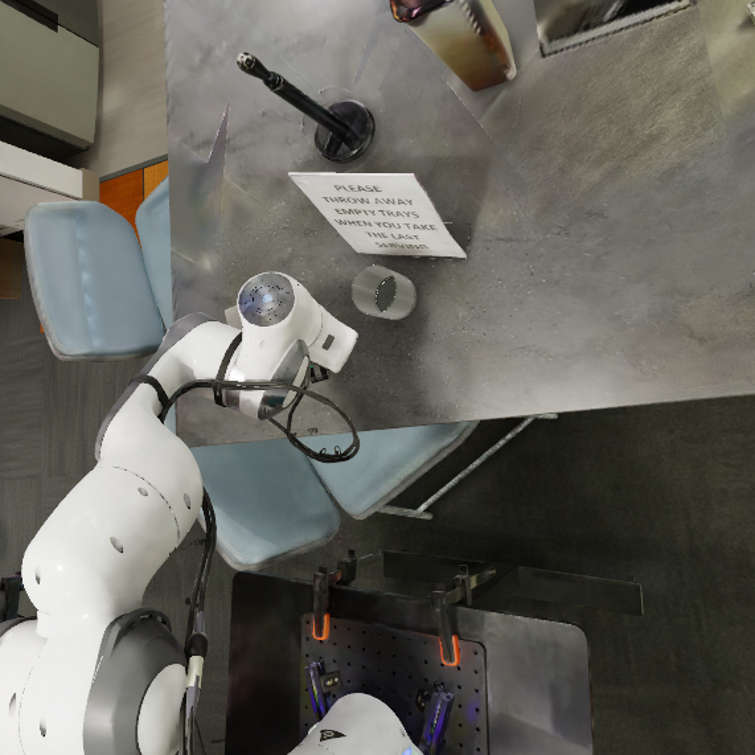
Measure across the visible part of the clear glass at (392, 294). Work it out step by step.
True size ≈ 11.3 cm
Edge pixels: (351, 284), (416, 300)
Apparent size = √((416 − 351)² + (300 − 284)²) = 67 px
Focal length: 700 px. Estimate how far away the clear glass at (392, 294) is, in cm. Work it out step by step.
Distance = focal length × true size / apparent size = 700 × 11.3 / 67 = 118.1 cm
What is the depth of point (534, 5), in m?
1.160
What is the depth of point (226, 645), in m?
2.375
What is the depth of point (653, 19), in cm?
106.1
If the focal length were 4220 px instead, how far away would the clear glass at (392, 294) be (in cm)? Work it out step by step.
Distance = focal length × true size / apparent size = 4220 × 11.3 / 67 = 711.7 cm
